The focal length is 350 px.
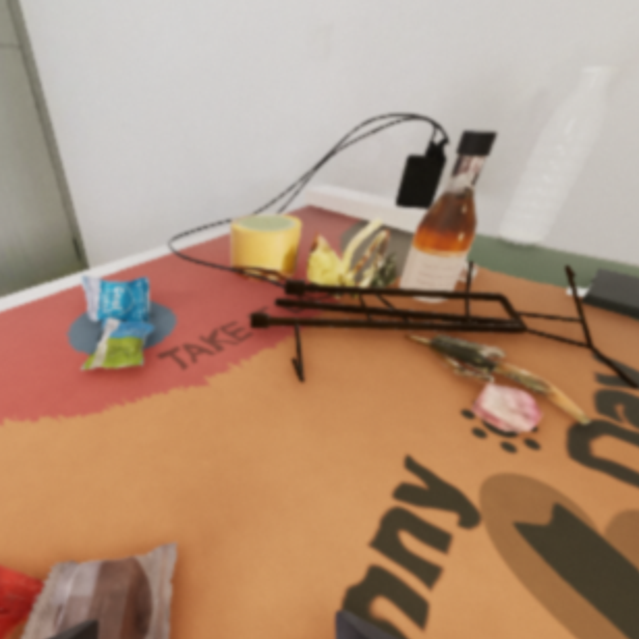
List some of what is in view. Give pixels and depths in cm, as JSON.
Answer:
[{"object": "yellow tape roll", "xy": [268, 233], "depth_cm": 35.2}, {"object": "black wire rack", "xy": [463, 322], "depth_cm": 33.6}, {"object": "glass bottle", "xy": [457, 223], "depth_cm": 34.5}, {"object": "blue snack packet", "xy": [133, 293], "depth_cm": 27.6}, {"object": "translucent white bottle", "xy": [530, 212], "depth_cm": 53.7}]

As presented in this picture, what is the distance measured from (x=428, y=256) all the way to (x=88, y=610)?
34.7 cm

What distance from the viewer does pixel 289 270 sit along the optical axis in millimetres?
386

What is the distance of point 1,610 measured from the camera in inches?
3.67

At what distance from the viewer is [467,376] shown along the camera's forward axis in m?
0.272

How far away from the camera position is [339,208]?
61.5cm

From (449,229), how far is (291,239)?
14.0 centimetres

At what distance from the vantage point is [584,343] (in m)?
0.339

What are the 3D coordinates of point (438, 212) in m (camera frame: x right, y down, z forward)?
(0.088, -0.085, 0.349)

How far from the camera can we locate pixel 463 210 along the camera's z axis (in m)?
0.345

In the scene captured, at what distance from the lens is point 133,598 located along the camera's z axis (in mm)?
104

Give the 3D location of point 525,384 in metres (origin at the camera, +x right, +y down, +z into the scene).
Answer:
(0.128, 0.051, 0.279)

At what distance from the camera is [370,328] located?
0.308 meters
